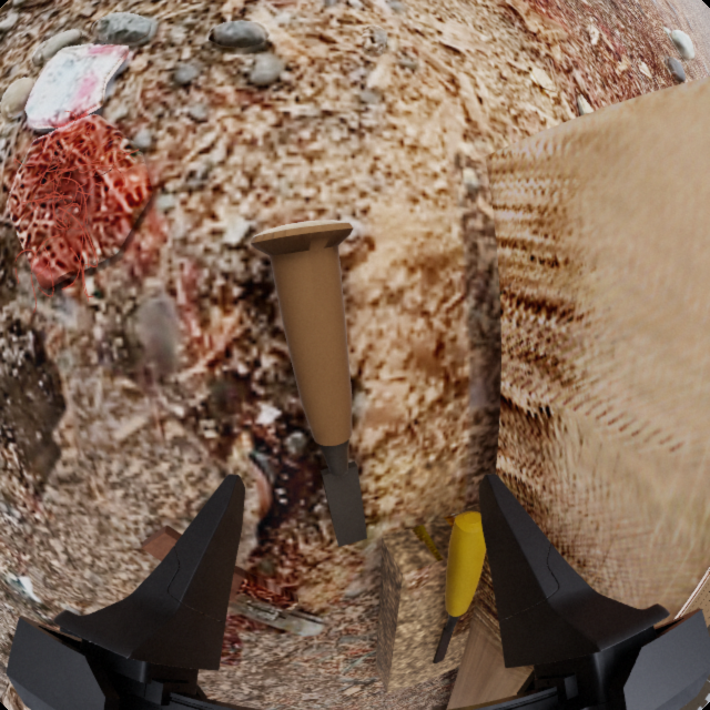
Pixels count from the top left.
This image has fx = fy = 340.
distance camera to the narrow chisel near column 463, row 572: 19.5cm
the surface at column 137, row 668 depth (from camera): 4.7cm
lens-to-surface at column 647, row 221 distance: 8.6cm
